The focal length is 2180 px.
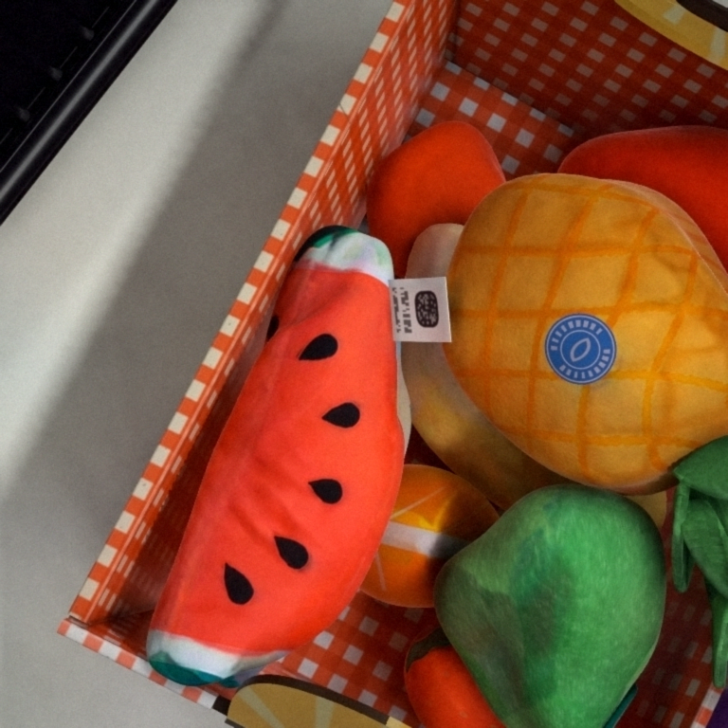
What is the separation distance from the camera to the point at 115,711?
708 millimetres

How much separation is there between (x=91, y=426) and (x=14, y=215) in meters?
0.07

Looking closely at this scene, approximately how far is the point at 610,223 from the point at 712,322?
0.04 meters

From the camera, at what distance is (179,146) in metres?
0.73

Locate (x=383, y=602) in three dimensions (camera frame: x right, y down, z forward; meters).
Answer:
(0.006, 0.079, 0.720)

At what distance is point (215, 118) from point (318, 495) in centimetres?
17.5

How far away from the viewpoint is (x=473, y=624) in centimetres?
64.3

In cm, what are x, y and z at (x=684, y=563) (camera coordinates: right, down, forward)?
(9.2, 5.7, 62.9)

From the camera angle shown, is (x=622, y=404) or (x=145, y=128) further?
(x=145, y=128)

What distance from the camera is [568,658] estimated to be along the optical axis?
24.55 inches

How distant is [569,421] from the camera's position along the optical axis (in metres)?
0.61

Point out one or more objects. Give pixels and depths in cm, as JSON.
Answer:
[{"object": "red watermelon plush", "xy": [321, 499], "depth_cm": 61.6}, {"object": "green plush", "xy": [575, 658], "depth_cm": 62.3}]

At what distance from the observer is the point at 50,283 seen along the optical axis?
0.72 meters

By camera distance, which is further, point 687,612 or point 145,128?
point 145,128

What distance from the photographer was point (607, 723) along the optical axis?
0.63 m

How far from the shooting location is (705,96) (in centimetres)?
69.9

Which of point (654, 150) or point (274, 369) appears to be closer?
point (274, 369)

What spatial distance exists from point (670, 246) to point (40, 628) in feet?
0.81
